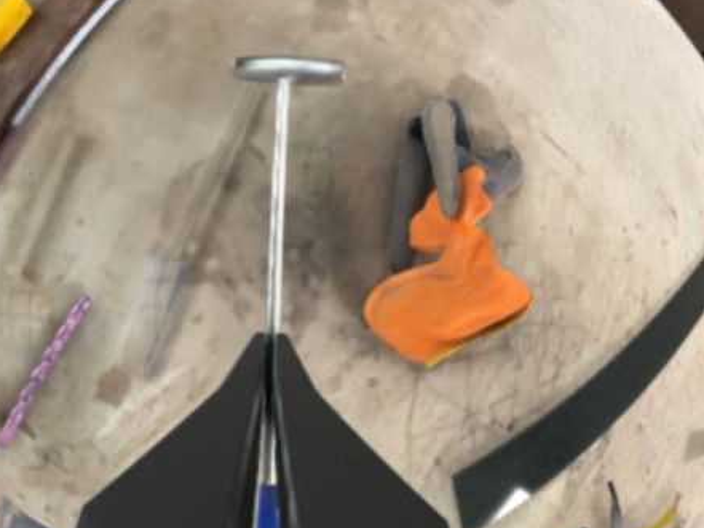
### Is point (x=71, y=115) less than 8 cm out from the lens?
No

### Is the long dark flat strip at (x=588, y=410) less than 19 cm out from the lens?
No

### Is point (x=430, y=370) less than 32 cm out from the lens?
Yes

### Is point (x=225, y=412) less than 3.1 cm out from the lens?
No

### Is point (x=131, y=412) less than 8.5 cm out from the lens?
No

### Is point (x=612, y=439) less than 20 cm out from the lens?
No

